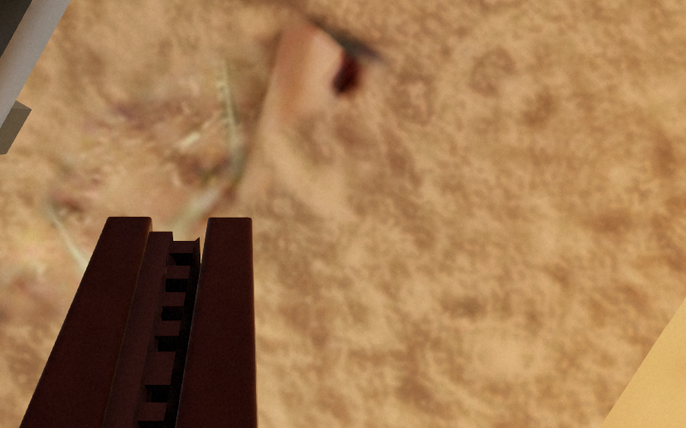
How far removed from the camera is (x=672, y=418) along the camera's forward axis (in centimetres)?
85.8

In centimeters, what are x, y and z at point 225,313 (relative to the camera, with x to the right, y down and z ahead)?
(-0.9, 0.8, 9.2)

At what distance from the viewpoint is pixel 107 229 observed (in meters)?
0.103

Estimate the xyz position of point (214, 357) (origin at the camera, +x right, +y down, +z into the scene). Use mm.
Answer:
(-9, 11, 87)

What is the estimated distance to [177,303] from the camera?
95 mm

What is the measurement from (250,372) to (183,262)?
1.9 cm

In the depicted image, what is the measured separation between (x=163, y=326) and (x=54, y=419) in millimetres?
14

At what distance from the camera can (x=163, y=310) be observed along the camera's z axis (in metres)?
0.095

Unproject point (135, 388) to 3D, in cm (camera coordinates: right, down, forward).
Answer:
(-1.5, 1.3, 8.5)

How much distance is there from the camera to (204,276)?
97 millimetres

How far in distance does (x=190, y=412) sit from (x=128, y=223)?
1.05 inches

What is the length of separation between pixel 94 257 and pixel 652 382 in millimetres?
797

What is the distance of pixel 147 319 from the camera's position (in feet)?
0.303

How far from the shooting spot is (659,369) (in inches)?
33.43

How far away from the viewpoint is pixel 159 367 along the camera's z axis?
88 mm

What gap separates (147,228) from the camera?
103 mm

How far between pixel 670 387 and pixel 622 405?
0.121ft

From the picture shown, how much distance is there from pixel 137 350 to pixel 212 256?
13mm
